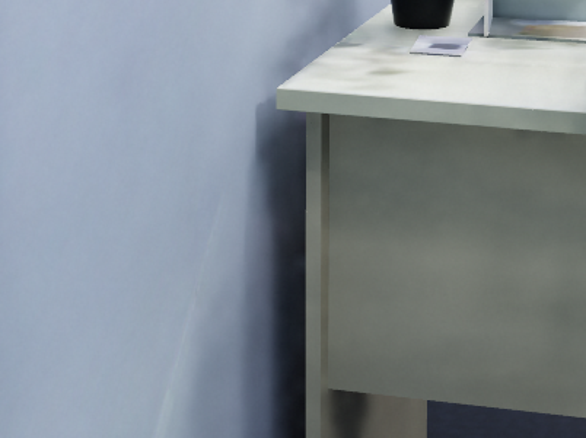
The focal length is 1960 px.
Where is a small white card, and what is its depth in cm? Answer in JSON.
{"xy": [455, 48], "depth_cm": 235.6}
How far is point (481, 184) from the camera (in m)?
2.218
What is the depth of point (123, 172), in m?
1.820
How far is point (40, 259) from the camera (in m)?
1.653
